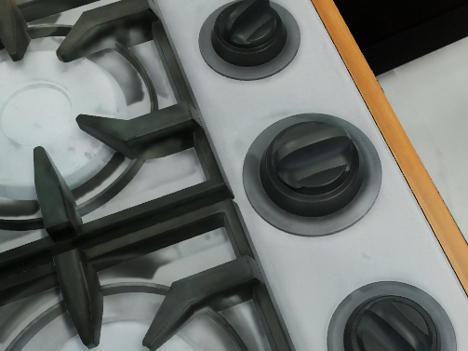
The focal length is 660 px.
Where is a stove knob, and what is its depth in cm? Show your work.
Pixel: (314, 171)
Opposite edges: (259, 168), (364, 168)
Size in pixels = 364 − 259 = 105 px
Actual size ≈ 4.4 cm
Distance = focal length × actual size ÷ size in pixels = 660 × 4.4 ÷ 105 = 27.7 cm
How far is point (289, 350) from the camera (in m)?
0.241
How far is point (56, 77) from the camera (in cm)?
30.0
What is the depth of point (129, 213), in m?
0.266
